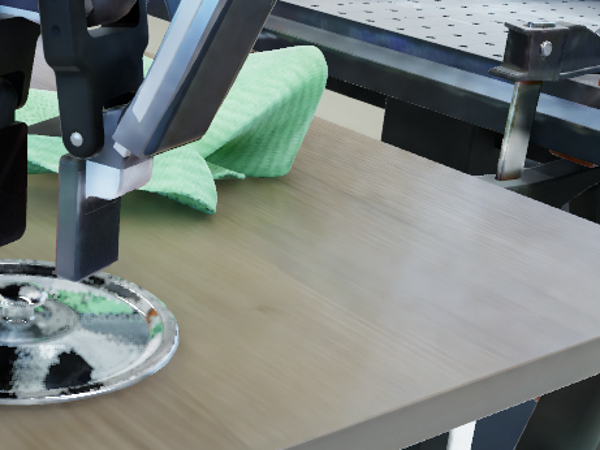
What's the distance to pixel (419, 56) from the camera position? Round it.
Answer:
27 inches or so.
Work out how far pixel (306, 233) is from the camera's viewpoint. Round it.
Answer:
The depth is 18 inches.
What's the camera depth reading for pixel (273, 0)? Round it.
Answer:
Pixel (273, 0) sits about 12 inches away.
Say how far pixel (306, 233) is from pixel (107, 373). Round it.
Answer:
6 inches
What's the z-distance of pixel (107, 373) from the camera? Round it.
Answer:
Roughly 13 inches from the viewpoint.
